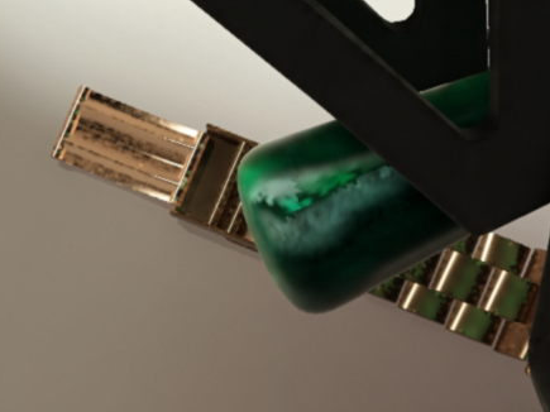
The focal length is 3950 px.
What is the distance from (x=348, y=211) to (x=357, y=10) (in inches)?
1.65

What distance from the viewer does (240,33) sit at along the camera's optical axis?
529 mm

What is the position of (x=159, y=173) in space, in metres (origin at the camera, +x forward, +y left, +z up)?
(0.698, 0.020, 0.006)

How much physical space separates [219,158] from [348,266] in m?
0.135

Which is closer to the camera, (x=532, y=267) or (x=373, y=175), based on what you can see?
(x=373, y=175)

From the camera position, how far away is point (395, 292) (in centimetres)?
69.2

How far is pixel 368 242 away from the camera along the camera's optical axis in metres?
0.568

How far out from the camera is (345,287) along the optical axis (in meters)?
0.571

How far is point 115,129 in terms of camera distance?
27.61 inches

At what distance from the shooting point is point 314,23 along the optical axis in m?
0.532

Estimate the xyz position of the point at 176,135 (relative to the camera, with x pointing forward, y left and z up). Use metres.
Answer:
(0.699, 0.017, 0.012)

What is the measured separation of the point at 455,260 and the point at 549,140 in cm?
14.0

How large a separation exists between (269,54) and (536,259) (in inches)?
6.60

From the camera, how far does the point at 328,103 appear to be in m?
0.541

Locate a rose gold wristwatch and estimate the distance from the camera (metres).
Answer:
(105, 140), 0.701 metres

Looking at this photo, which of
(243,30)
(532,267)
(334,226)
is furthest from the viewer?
(532,267)

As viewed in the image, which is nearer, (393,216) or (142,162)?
(393,216)

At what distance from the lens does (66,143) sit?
27.56 inches
